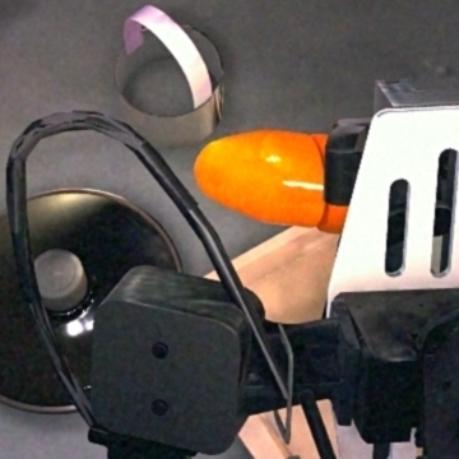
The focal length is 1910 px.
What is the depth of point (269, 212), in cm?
70.3
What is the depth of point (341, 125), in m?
0.676
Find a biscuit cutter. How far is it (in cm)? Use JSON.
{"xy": [172, 36], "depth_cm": 92.3}
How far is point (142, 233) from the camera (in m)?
0.937
